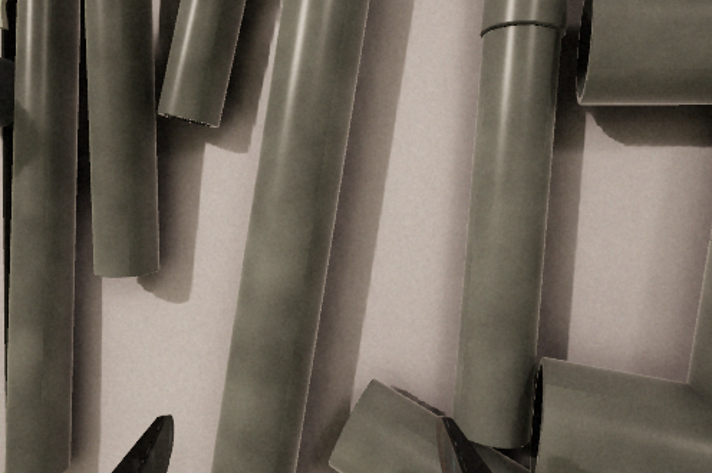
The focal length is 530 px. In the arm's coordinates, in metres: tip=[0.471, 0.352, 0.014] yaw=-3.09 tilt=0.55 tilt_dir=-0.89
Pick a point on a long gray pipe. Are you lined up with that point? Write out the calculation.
Long gray pipe: pixel (310, 111)
Spot straight below the gripper: (388, 340)
Gap right in the picture ≈ -0.017 m
Gap up in the picture ≈ 0.070 m
Picture right, in the arm's axes = (cos(yaw), sin(yaw)) = (cos(-3.09), sin(-3.09)) = (-0.999, -0.052)
Picture up, in the arm's axes = (-sin(yaw), cos(yaw)) = (0.052, -0.999)
Move = gap right × picture right + gap up × picture up = -0.017 × (-0.999, -0.052) + 0.070 × (0.052, -0.999) = (0.021, -0.069) m
New position = tip + move = (0.471, 0.352) + (0.021, -0.069) = (0.492, 0.283) m
Distance to move = √(0.021² + (-0.069)²) = 0.072 m
Lined up (within 0.02 m)? 0.072 ≥ 0.02, so no
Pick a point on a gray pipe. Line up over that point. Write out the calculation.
Gray pipe: pixel (36, 321)
Spot straight below the gripper: (388, 340)
Gap right in the picture ≈ -0.125 m
Gap up in the picture ≈ 0.001 m
Picture right, in the arm's axes = (cos(yaw), sin(yaw)) = (cos(-3.09), sin(-3.09)) = (-0.999, -0.052)
Picture up, in the arm's axes = (-sin(yaw), cos(yaw)) = (0.052, -0.999)
Move = gap right × picture right + gap up × picture up = -0.125 × (-0.999, -0.052) + 0.001 × (0.052, -0.999) = (0.125, 0.006) m
New position = tip + move = (0.471, 0.352) + (0.125, 0.006) = (0.596, 0.358) m
Distance to move = √(0.125² + 0.006²) = 0.125 m
Lined up already (within 0.02 m)? 0.125 ≥ 0.02, so no
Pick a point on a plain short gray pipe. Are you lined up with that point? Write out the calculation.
Plain short gray pipe: pixel (184, 76)
Spot straight below the gripper: (388, 340)
Gap right in the picture ≈ -0.063 m
Gap up in the picture ≈ 0.084 m
Picture right, in the arm's axes = (cos(yaw), sin(yaw)) = (cos(-3.09), sin(-3.09)) = (-0.999, -0.052)
Picture up, in the arm's axes = (-sin(yaw), cos(yaw)) = (0.052, -0.999)
Move = gap right × picture right + gap up × picture up = -0.063 × (-0.999, -0.052) + 0.084 × (0.052, -0.999) = (0.067, -0.081) m
New position = tip + move = (0.471, 0.352) + (0.067, -0.081) = (0.538, 0.271) m
Distance to move = √(0.067² + (-0.081)²) = 0.105 m
Lined up (within 0.02 m)? 0.105 ≥ 0.02, so no
